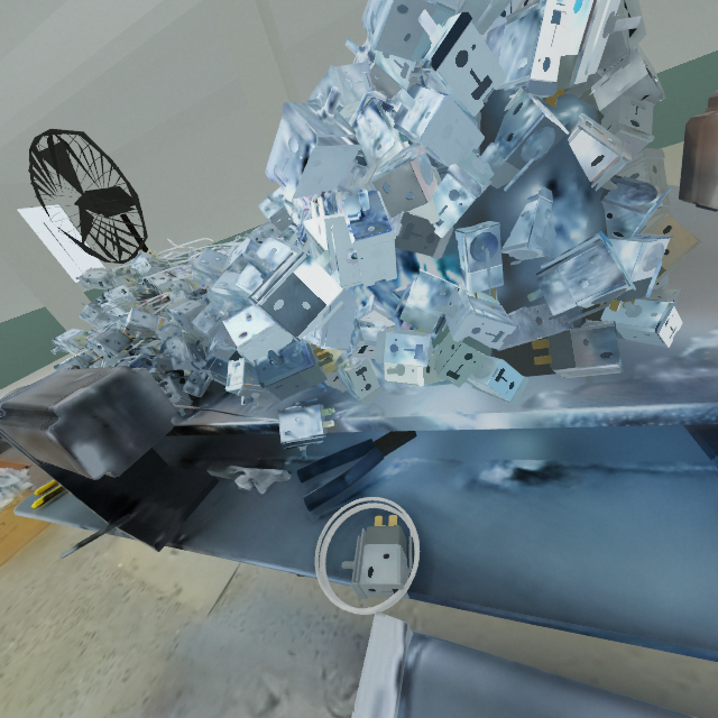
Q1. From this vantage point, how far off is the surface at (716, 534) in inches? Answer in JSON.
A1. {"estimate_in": 7.5}

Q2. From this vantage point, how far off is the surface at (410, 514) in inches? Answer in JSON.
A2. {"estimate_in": 10.5}

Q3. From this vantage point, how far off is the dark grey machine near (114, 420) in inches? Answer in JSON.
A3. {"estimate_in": 10.1}

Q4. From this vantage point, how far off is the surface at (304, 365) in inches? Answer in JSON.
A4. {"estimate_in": 8.4}

